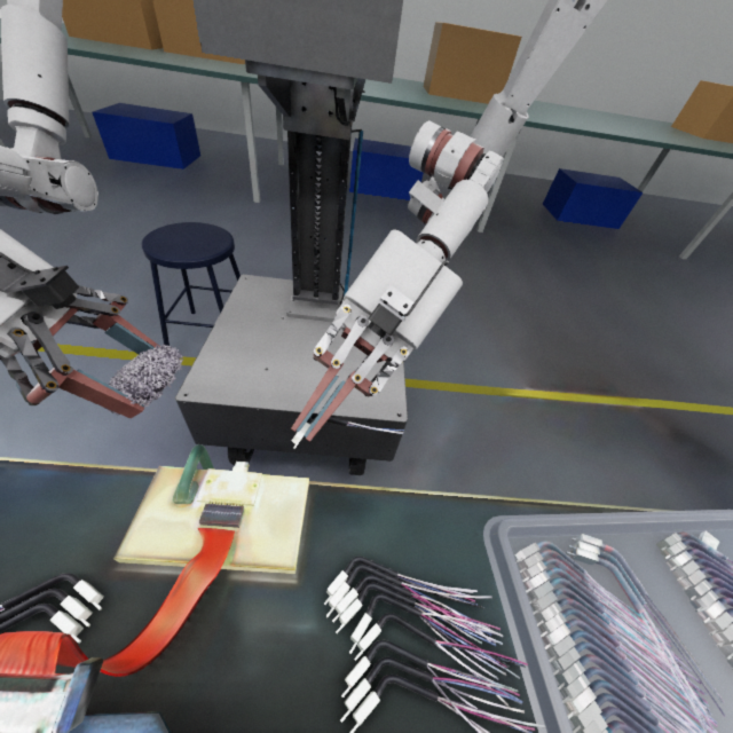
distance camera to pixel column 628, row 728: 23.2 cm
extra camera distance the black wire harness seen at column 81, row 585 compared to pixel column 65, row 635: 9.5 cm
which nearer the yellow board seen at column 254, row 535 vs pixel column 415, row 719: Pixel column 415, row 719
